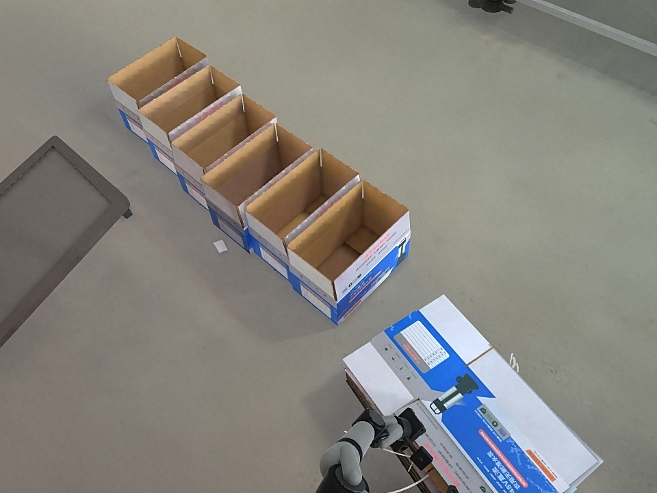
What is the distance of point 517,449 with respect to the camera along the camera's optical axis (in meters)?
1.513

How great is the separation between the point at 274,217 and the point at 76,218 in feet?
2.687

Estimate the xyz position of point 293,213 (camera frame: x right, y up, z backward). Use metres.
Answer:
(-0.141, 0.136, -2.226)

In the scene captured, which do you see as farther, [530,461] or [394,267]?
[394,267]

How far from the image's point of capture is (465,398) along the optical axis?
1596 mm

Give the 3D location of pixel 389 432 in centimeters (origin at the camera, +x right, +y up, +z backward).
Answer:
(14.8, -45.7, -135.7)

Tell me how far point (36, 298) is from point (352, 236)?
121.1cm

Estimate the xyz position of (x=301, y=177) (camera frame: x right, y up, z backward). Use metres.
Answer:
(-0.105, 0.266, -2.112)

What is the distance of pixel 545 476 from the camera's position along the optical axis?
57.97 inches

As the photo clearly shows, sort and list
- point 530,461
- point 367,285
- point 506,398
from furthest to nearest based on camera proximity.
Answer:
point 367,285, point 506,398, point 530,461

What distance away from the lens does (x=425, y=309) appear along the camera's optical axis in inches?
69.52

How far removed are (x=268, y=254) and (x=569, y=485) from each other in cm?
119.7

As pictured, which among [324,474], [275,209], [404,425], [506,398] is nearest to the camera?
[324,474]

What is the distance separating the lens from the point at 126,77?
2.446 metres

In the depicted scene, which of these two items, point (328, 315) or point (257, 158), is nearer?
point (328, 315)

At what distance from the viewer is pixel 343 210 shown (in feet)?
6.594

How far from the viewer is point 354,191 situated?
1.992m

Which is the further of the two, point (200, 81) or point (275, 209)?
point (200, 81)

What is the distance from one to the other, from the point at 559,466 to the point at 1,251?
6.827 ft

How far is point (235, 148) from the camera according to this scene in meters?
2.106

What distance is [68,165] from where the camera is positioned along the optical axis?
2364mm

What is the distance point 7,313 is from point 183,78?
120.8 centimetres

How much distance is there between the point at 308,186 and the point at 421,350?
838 millimetres
